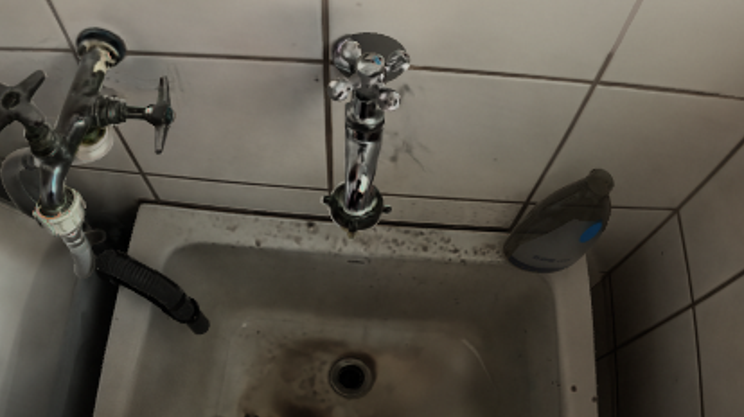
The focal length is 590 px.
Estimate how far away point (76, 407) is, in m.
0.63
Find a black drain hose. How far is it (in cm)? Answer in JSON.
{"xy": [133, 274], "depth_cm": 57.7}
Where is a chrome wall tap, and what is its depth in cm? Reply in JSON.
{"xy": [358, 214], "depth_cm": 35.2}
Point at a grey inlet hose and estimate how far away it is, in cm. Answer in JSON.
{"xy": [58, 227], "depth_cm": 36.7}
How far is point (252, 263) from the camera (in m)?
0.68
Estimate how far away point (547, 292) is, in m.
0.61
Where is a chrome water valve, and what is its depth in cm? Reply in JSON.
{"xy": [53, 155], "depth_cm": 35.4}
